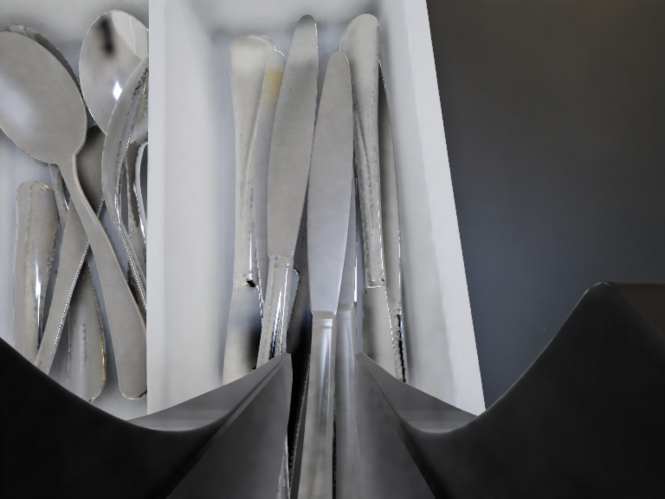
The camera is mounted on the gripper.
the knife @ 288,132 ahead of fingertips along the gripper's axis: 8.7 cm
gripper lateral delta to the silver spoon @ 123,123: Left: 6.9 cm
lateral gap from the gripper to the spoon @ 29,115: Left: 12.7 cm
left/right shift for the spot at pixel 661,271: Right: 14.1 cm
claw tip to the spot at pixel 161,175 distance: 8.2 cm
jaw tip to the silver knife @ 329,223 distance: 5.9 cm
fingertip plane to the silver spoon @ 123,123: 5.9 cm
